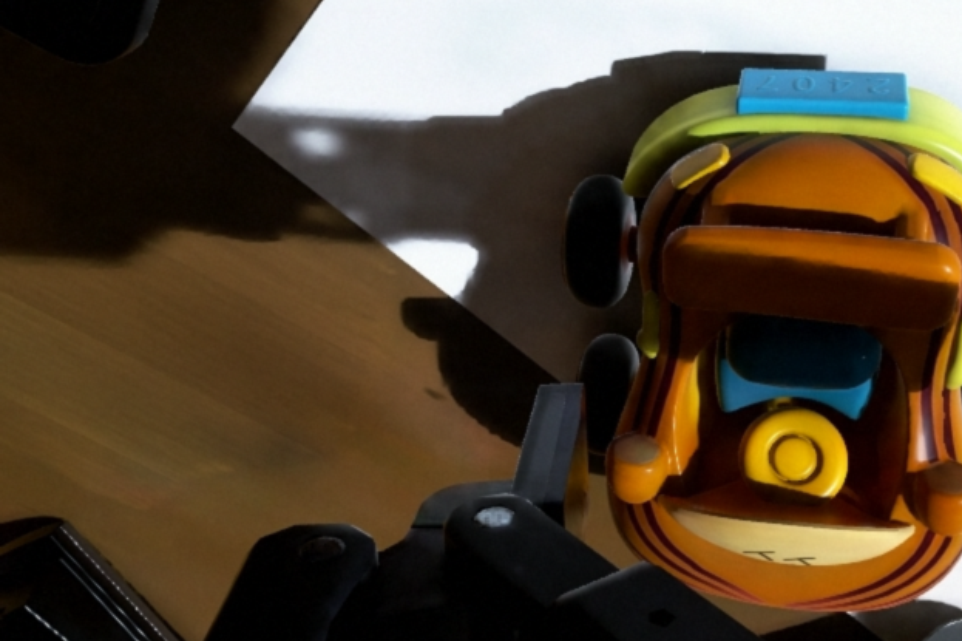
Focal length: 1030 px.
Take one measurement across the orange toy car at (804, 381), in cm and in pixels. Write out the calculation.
Actual size ~ 11.1 cm
Edges: (798, 610), (813, 71)
Size in pixels = sqrt((813 - 798)**2 + (610 - 71)**2) = 539 px
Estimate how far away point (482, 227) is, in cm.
24.8
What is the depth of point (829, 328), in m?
0.185
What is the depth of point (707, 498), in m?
0.204
